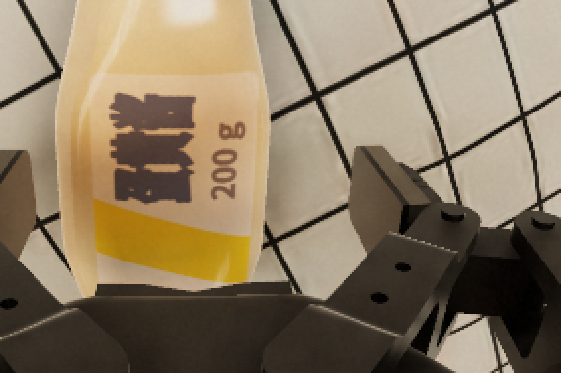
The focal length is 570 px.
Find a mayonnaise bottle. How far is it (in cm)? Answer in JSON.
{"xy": [188, 194], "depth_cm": 16.3}
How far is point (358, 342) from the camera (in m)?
0.059
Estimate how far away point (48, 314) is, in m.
0.068
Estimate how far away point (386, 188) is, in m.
0.120
